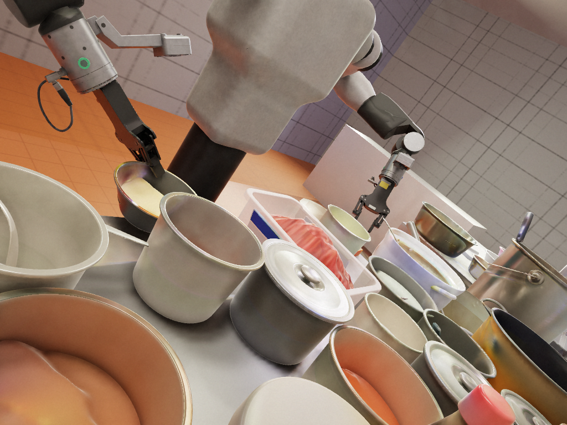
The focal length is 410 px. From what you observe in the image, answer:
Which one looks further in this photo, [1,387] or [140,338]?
[140,338]

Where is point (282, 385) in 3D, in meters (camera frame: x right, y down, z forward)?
(-0.001, 0.099, 0.233)

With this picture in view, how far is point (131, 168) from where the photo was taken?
589 millimetres

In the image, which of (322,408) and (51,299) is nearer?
(322,408)

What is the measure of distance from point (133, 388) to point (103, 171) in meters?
2.204

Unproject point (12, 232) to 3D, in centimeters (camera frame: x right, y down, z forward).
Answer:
(-22.0, 1.6, 33.1)

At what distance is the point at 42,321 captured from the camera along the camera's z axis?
0.955 feet

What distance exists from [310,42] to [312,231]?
0.338 m

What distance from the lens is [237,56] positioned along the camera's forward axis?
0.724m

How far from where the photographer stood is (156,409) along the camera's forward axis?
11.61 inches

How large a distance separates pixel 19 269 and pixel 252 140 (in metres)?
0.613

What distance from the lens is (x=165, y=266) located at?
430 mm

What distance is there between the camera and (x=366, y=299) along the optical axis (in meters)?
0.621

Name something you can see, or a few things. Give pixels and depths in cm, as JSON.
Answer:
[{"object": "lidded pot", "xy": [269, 306], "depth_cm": 47.8}]

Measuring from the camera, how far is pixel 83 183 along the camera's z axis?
2079 millimetres

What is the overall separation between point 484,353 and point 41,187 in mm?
688

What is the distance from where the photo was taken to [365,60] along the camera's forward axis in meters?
0.928

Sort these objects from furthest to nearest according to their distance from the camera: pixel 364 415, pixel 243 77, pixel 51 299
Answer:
1. pixel 243 77
2. pixel 364 415
3. pixel 51 299
